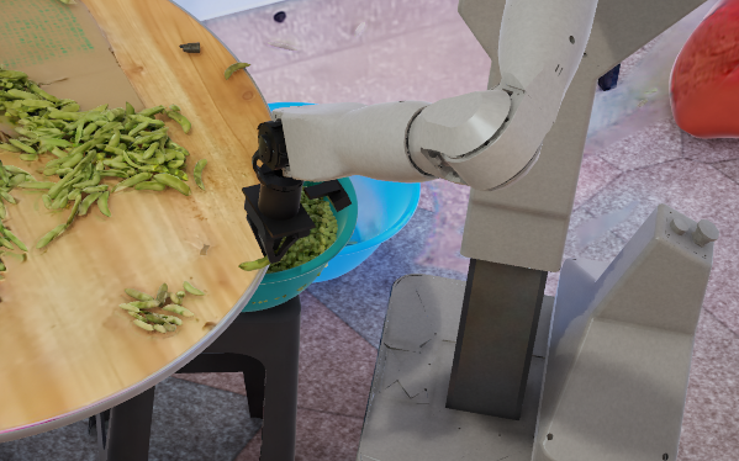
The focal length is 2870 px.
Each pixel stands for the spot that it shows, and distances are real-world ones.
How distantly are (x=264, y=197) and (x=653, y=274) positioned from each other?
2.520ft

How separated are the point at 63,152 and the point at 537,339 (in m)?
0.966

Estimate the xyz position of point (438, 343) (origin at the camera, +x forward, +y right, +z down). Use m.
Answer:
(4.766, 0.115, 0.187)

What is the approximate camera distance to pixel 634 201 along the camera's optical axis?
17.906 ft

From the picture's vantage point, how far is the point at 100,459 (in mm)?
4639

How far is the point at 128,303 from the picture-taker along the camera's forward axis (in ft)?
13.179

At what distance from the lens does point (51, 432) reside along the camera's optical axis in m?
4.849

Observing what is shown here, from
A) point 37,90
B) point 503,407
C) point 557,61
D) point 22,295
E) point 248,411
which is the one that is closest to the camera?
point 557,61

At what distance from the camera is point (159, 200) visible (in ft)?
13.763

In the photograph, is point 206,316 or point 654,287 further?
point 654,287

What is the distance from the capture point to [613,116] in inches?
222.28

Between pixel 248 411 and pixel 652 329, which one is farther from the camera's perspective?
pixel 248 411

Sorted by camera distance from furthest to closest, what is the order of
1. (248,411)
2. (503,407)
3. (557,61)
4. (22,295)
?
(248,411) → (503,407) → (22,295) → (557,61)

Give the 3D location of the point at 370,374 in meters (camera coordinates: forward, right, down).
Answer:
(5.033, 0.002, 0.252)

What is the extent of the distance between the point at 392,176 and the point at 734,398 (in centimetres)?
158.7

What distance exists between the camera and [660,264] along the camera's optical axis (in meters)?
4.413

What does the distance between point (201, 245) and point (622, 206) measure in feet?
4.920

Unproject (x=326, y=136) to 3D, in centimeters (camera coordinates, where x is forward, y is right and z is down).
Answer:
(374.7, -5.6, -12.3)

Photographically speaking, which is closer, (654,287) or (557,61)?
(557,61)

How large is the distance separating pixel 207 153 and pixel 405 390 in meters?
0.616

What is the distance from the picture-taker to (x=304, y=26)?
226.84 inches

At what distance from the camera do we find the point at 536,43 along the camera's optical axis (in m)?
3.557

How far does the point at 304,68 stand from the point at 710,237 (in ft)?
4.778
